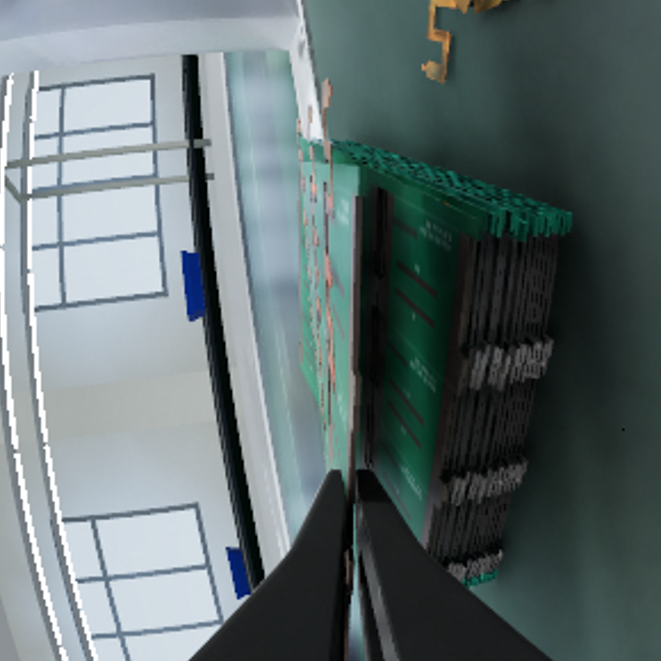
### I'm trying to figure out if the point at (611, 124) or the grey post near (46, 12) is closer to the camera. Which?
point at (611, 124)

### Check whether the distance from the camera to the point at (288, 185) is below 20 inches. Answer yes or no.
yes

### I'd like to know which is nearer the camera: the point at (384, 178) or the green circuit board panel near (333, 194).
green circuit board panel near (333, 194)

### Estimate how far from the lens the point at (64, 23) is. I need it in inches. Leave out the unit.
9.9

### Hey, which is nearer the camera, the point at (520, 415) or the point at (377, 559)?
point at (377, 559)

### i need the depth for the point at (511, 598)
I need it in inches. Leave out the unit.
6.0

### The grey post near (46, 12) is how far from the green circuit board panel near (333, 194), in inches? Leave out the unit.
10.8

